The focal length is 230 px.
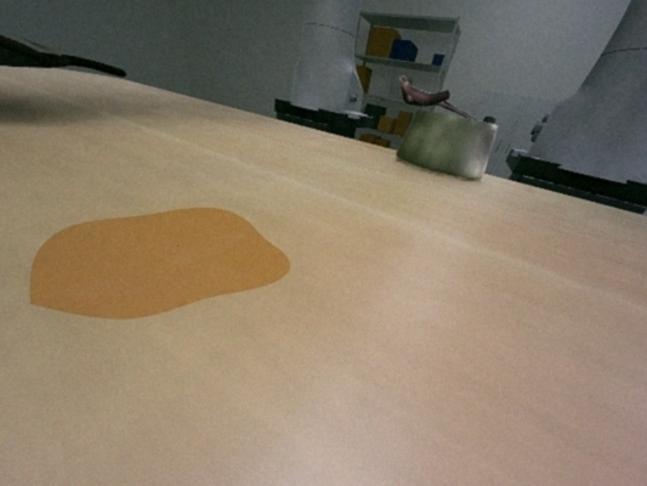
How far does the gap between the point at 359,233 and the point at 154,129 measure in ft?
0.637

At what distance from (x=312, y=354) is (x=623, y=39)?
51.5cm

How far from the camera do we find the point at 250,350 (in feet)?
0.151

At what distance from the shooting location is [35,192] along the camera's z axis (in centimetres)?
8.4

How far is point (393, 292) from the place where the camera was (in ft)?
0.219

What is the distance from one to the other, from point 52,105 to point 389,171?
0.283m

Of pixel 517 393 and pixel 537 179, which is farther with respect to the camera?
pixel 537 179

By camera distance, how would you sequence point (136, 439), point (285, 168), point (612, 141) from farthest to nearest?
point (612, 141) > point (285, 168) > point (136, 439)

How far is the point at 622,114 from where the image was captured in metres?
0.272

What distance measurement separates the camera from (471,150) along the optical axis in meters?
0.211

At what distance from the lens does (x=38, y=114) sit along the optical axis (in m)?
0.170

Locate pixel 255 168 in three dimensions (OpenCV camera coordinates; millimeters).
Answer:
(-40, -46, 146)

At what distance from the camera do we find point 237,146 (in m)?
0.187

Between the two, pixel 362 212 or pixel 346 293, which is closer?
pixel 346 293

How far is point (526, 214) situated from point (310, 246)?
0.551 ft

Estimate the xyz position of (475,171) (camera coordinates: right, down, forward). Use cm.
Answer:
(15.2, -7.0, 22.2)

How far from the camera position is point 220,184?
0.116 m
